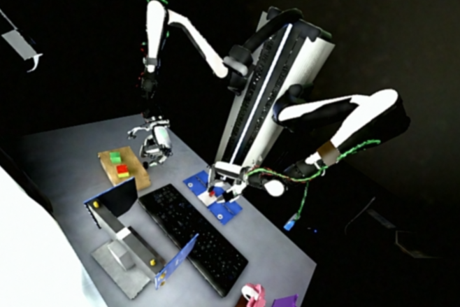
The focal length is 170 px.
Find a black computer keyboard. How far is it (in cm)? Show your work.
Pixel: (172, 210)
Endpoints: (156, 189), (236, 280)
Apparent size = √((236 − 156)² + (280 − 189)²) = 121 px
Actual size ≈ 44.4 cm
Depth = focal length × actual size / apparent size = 170 × 44.4 / 121 = 62.4 cm
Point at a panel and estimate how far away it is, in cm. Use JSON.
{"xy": [119, 198], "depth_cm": 49.7}
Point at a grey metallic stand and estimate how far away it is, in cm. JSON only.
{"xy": [126, 270], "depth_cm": 48.6}
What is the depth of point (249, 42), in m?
0.46
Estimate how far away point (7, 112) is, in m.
0.68
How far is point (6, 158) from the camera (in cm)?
40.6
